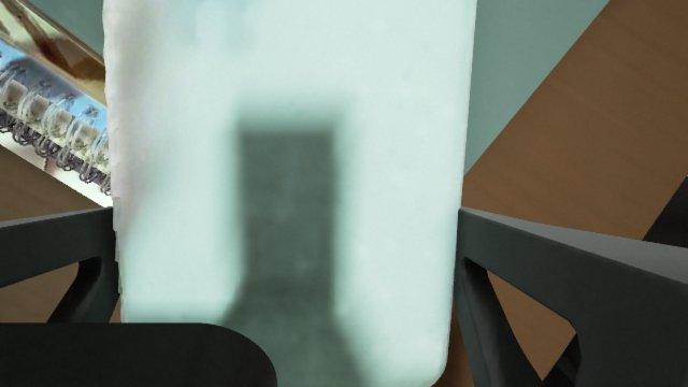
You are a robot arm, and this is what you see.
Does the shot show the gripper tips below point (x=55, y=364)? no
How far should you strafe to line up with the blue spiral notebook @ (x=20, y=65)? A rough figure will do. 4 inches left
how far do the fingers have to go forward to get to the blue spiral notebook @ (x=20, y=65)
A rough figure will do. 2 inches
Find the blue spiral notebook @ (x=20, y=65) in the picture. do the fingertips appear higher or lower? lower
